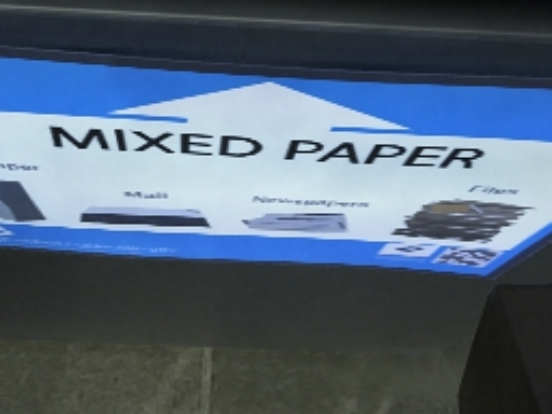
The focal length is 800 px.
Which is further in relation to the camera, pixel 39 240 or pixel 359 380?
pixel 359 380

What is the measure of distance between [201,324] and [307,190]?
0.37 meters

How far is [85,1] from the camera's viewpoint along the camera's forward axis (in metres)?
0.20

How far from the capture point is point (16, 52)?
211mm

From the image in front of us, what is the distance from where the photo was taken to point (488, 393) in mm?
84

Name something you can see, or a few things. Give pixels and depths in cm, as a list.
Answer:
- mixed paper cabinet door [229, 91]: 23.1 cm

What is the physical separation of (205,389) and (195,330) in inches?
6.43

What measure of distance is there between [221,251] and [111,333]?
1.137 ft

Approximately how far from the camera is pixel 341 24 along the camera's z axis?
0.20 metres

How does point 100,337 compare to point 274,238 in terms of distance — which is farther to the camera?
point 100,337

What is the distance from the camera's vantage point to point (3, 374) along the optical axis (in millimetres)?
821

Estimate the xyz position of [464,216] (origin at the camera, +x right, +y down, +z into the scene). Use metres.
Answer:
(0.080, 0.004, 0.349)

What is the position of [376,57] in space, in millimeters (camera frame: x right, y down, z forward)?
(27, -41, 218)

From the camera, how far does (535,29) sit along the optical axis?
0.21 metres

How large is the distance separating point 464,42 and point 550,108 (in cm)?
4.8

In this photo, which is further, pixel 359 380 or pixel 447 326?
pixel 359 380

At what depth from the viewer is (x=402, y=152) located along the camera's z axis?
277 mm

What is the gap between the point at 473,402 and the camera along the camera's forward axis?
3.51 inches
